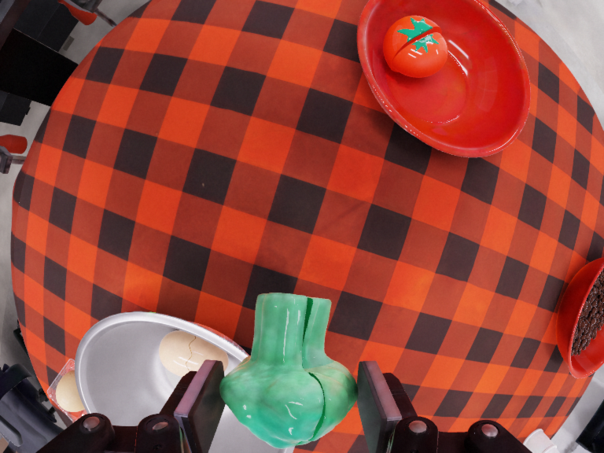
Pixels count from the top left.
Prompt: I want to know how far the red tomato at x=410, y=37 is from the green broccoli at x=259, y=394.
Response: 24.6 cm

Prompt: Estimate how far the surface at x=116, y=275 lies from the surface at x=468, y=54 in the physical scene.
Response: 40.9 cm

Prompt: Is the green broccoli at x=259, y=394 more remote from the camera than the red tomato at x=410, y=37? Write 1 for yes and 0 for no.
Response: 0

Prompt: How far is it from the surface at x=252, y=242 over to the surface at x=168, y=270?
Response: 8.4 cm

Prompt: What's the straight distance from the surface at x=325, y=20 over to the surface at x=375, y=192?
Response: 16.9 cm

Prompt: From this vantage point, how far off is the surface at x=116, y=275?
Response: 24.8 cm

